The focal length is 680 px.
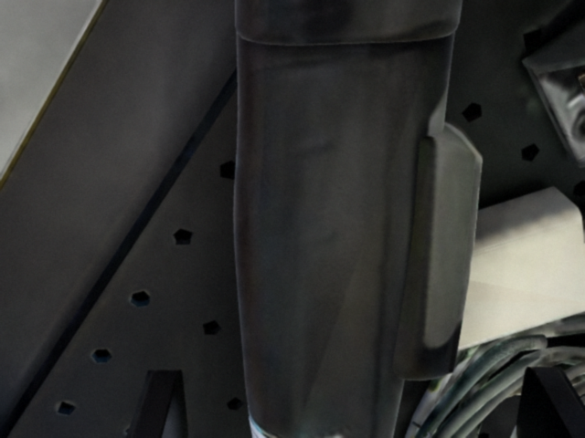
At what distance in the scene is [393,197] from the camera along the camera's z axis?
0.148 m

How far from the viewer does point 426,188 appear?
0.489 ft

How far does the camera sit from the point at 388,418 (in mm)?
179

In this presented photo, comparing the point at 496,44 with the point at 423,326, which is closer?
the point at 423,326

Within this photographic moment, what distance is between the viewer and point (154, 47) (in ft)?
0.595

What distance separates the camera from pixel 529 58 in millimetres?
186

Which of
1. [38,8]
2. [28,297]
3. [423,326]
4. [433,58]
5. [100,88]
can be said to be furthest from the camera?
[38,8]

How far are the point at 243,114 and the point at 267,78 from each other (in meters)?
0.012

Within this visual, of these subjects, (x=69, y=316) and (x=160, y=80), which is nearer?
(x=160, y=80)

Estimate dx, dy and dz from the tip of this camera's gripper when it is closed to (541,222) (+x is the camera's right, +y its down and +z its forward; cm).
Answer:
(5.7, -3.8, 2.4)

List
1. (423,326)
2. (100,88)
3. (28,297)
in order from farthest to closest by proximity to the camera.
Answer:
(28,297) → (100,88) → (423,326)

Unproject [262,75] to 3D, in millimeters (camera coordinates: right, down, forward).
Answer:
(-6, -30, 141)

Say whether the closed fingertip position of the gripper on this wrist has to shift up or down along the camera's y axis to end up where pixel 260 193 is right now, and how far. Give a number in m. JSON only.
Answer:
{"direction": "up", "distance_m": 0.045}

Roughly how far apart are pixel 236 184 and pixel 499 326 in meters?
0.101

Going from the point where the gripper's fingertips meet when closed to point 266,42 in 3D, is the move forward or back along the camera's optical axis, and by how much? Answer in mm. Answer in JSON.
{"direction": "back", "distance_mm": 37}

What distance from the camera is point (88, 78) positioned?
0.182m

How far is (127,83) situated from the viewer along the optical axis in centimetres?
18.5

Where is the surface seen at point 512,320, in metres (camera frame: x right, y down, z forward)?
(0.067, 0.031, 0.208)

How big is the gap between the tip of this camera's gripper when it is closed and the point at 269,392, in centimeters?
2.1

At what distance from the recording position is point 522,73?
0.628 feet

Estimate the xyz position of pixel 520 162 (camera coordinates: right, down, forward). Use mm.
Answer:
(70, -17, 207)

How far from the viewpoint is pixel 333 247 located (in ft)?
0.496

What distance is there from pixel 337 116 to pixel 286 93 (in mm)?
12

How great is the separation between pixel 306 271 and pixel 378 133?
3.5 centimetres

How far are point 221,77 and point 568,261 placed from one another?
0.114 meters

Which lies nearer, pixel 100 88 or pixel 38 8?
pixel 100 88

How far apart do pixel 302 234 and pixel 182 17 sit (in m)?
0.071
